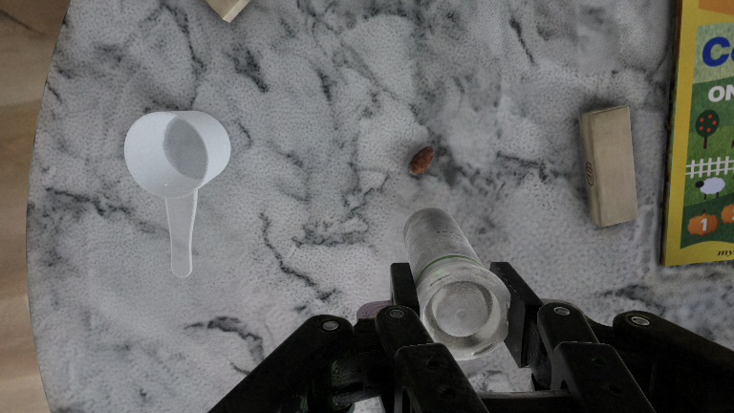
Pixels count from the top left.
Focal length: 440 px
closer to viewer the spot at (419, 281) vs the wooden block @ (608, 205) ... the spot at (419, 281)
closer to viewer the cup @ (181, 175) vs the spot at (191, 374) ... the cup @ (181, 175)
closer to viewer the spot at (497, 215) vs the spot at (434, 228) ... the spot at (434, 228)
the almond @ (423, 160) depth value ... 282 mm
